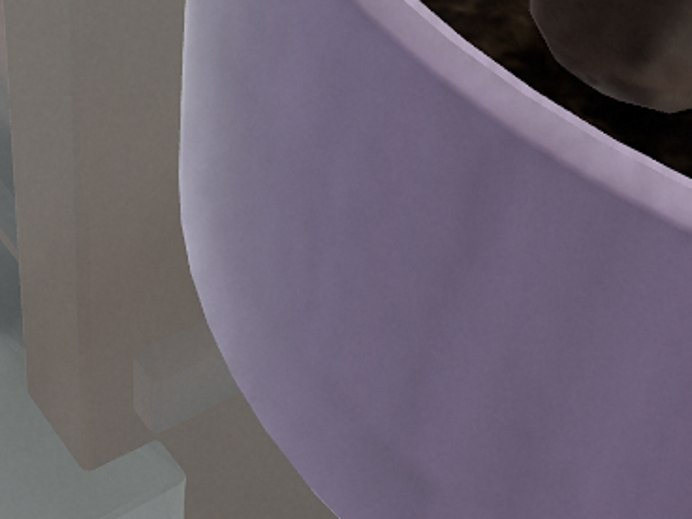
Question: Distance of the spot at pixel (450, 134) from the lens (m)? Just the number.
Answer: 0.142

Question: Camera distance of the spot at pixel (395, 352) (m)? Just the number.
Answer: 0.164

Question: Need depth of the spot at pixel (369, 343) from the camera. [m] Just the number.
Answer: 0.167

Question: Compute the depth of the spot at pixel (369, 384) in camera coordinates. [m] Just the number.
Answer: 0.171

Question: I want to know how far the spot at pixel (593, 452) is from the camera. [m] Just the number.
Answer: 0.154

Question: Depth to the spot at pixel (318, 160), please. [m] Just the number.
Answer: 0.160

